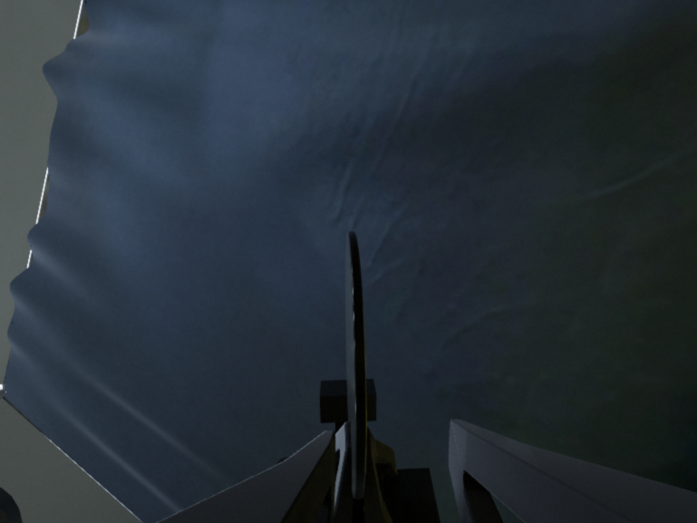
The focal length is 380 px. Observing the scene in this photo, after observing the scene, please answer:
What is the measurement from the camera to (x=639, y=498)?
44mm

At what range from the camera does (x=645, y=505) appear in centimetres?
4.1

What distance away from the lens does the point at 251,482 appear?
60mm

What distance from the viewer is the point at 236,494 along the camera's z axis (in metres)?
0.055

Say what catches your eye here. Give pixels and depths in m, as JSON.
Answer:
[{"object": "black coaster", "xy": [355, 367], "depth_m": 0.119}]

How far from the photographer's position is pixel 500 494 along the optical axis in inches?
2.68

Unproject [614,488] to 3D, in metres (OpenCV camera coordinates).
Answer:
(0.035, 0.029, 0.047)

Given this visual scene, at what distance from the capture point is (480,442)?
3.07 inches

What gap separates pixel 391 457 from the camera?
0.706ft

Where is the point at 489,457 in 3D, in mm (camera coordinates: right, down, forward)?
(28, 39, 73)

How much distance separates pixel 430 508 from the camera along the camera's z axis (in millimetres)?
226
